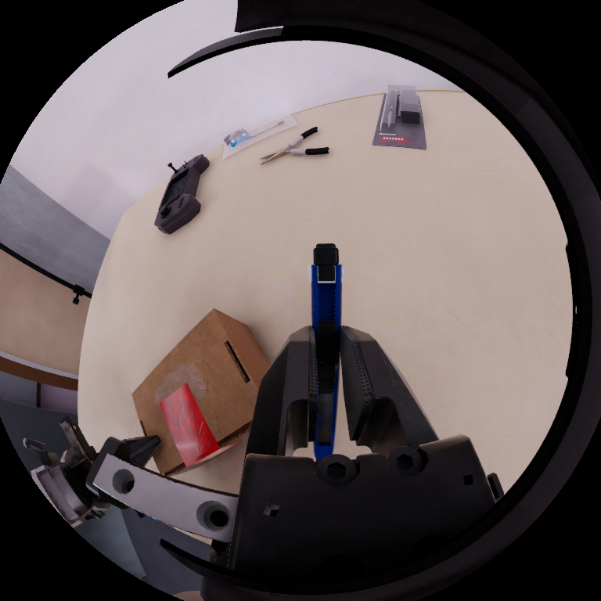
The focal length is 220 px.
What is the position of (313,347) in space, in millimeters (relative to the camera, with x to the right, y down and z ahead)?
(4, 15, 73)

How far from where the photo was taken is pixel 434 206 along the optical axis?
20.4 centimetres

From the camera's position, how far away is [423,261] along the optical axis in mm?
189

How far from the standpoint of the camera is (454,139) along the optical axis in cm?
23.0

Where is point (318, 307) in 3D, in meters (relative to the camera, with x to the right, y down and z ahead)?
(0.008, 0.003, 0.098)

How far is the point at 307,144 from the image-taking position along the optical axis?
12.71 inches

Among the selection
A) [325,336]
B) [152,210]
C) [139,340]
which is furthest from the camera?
[152,210]

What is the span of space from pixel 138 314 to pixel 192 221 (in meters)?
0.190

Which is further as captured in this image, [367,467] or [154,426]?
[154,426]

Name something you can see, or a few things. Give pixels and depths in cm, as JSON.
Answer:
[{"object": "clear plastic bag", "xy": [246, 137], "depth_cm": 38.2}, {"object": "dark grey handheld controller", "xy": [181, 209], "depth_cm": 31.9}, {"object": "pliers", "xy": [275, 153], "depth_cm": 32.7}]

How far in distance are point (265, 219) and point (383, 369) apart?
0.857 feet

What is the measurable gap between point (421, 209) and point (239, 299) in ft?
0.756

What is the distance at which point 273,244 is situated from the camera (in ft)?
0.840

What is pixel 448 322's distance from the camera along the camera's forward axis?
163 millimetres

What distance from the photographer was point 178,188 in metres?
0.382

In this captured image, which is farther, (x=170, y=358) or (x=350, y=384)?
(x=170, y=358)

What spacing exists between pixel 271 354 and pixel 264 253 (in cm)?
11.7

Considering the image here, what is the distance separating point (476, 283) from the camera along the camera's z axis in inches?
6.41
